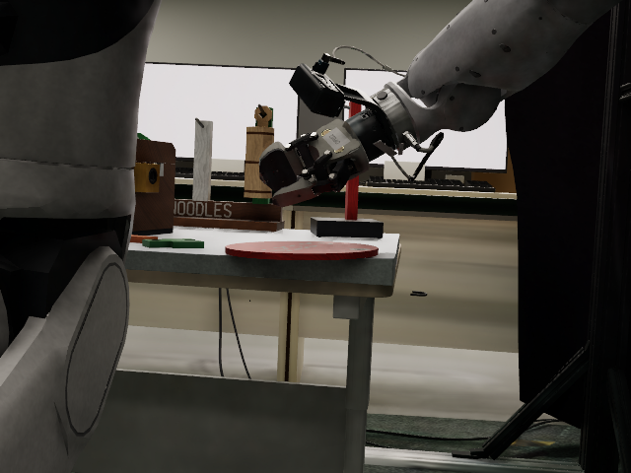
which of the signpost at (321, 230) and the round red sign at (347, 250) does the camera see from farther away the signpost
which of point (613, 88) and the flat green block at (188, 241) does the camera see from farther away point (613, 88)
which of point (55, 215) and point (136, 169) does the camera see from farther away point (136, 169)
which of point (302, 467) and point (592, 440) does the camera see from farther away point (592, 440)
